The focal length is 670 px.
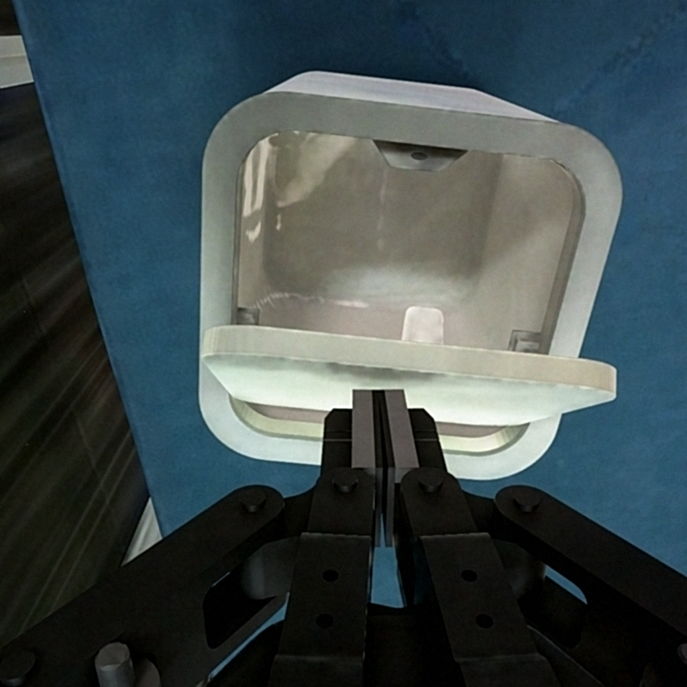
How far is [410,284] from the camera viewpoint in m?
0.409

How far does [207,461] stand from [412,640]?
38.4 centimetres

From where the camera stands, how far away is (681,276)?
1.337ft

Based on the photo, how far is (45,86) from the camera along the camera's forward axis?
0.364 meters

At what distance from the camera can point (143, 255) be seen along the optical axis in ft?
1.329

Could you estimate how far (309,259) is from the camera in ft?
1.321

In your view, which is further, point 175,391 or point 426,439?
point 175,391

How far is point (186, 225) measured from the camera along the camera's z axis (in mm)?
397

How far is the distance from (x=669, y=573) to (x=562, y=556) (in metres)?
0.017

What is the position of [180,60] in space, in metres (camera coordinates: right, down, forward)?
(-0.087, -0.151, 0.358)

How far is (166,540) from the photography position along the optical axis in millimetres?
121

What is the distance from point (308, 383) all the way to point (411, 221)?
21.0 centimetres

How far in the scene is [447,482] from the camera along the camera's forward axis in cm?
13.7

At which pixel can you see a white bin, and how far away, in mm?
(521,208), 324 mm

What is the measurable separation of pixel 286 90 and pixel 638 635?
0.185 m

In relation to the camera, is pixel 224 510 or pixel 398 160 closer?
pixel 224 510

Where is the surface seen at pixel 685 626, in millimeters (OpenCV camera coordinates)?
(53, 44, 104)

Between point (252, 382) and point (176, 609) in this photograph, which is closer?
point (176, 609)
